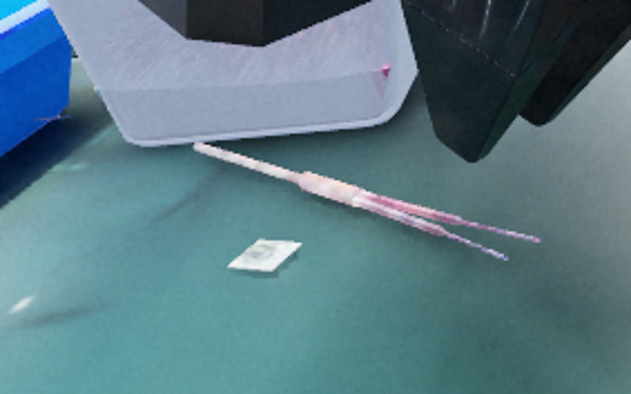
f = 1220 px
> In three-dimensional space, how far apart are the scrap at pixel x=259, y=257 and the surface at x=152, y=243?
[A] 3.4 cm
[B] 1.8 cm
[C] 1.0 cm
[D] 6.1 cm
A
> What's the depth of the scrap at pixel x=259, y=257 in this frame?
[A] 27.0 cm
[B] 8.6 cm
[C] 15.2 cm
A
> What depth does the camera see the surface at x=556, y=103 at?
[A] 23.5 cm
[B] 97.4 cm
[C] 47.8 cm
A
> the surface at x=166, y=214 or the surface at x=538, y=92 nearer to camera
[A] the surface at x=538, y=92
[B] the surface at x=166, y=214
A
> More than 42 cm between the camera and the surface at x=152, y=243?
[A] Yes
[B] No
B
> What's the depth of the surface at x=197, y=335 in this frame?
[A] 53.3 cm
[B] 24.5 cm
B
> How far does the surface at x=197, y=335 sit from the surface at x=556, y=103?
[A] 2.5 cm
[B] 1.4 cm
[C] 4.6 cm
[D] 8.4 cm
D
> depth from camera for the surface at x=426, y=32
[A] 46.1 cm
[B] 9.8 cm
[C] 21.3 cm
C
